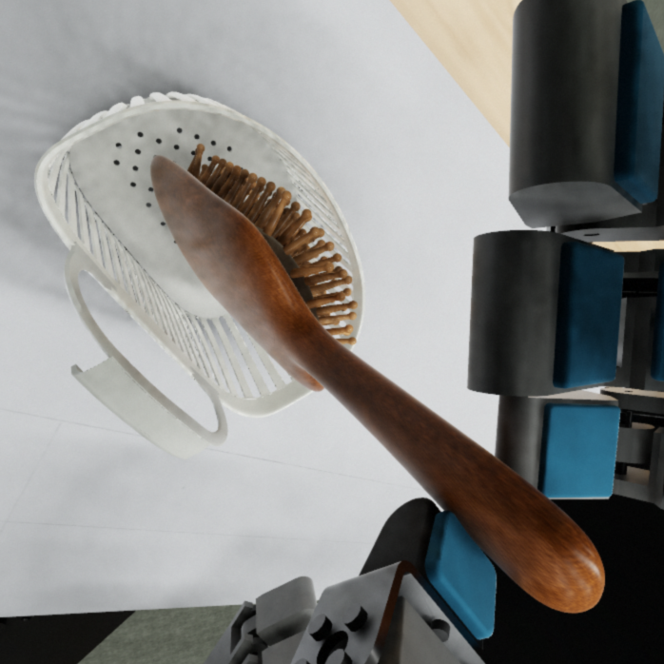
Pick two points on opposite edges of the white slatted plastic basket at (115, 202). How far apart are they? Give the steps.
Real size ~ 14.3 cm
Edges: (101, 111), (276, 412)
Size in the image = sqrt((276 - 101)**2 + (412 - 111)**2) = 348 px
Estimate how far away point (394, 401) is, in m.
0.12
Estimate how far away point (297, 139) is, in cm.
25.1
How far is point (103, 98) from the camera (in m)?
0.21
